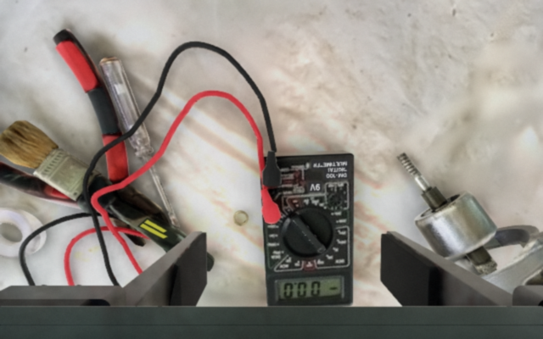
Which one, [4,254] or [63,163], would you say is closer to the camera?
[63,163]

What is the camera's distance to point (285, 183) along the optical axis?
0.680 ft

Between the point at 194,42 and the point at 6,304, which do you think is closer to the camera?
the point at 6,304

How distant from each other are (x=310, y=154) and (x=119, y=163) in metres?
0.141

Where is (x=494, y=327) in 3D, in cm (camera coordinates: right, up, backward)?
(3.4, -2.4, -4.3)

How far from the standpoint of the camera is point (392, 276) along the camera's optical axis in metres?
0.121

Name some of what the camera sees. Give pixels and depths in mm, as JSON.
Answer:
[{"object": "clear cylinder", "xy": [124, 107], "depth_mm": 206}, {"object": "black multimeter", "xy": [293, 219], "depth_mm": 208}, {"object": "black handled paint brush", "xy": [25, 141], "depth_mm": 199}]

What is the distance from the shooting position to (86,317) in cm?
4.6

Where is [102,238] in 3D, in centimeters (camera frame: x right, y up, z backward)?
(-12.7, -5.2, -21.5)

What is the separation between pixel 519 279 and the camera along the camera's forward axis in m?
0.165

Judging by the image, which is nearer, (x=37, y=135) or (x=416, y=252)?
(x=416, y=252)

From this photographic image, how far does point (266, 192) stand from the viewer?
0.635 feet

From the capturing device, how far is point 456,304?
3.29 inches

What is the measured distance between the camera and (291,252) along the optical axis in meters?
0.217

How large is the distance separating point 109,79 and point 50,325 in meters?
0.197

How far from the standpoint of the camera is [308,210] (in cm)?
21.1

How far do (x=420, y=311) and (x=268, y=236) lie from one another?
170 mm

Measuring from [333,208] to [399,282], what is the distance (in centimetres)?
9.9
